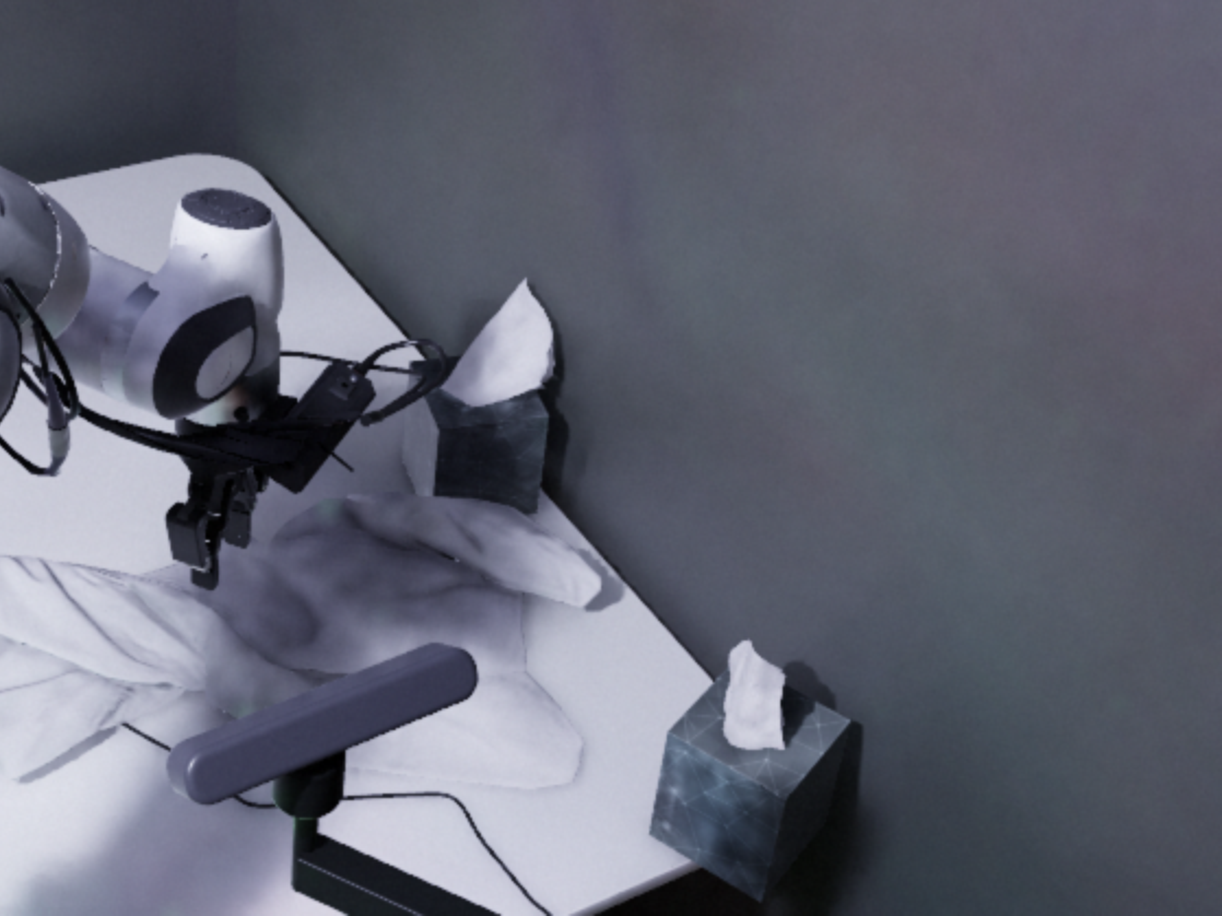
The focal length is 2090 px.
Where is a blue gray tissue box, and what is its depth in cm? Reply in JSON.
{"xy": [744, 840], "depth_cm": 167.5}
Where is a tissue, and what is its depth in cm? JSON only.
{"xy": [499, 348], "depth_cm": 203.1}
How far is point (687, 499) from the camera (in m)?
1.892
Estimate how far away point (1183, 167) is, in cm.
128.5
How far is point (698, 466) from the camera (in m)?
1.863
